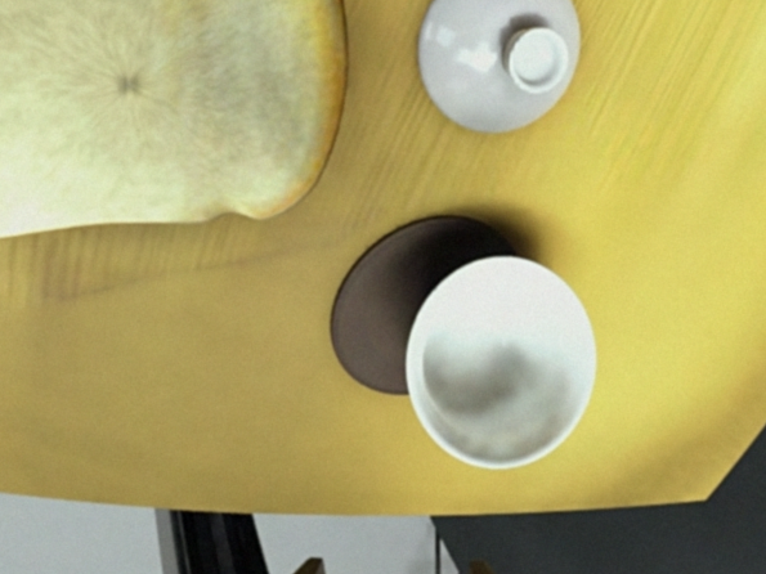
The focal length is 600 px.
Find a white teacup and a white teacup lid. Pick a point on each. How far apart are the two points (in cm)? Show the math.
White teacup: at (489, 330), depth: about 29.0 cm
White teacup lid: at (497, 19), depth: about 20.0 cm
Offset across the image: about 11.3 cm
Depth offset = 29.0 - 20.0 = 9.0 cm
Straight-line distance = sqrt(offset across the image^2 + depth offset^2) = sqrt(11.3^2 + 9.0^2) = 14.4 cm
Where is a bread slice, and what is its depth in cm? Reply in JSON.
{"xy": [67, 19], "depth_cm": 12.8}
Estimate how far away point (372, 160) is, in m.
0.232
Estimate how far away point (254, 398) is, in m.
0.277
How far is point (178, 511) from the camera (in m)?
0.616
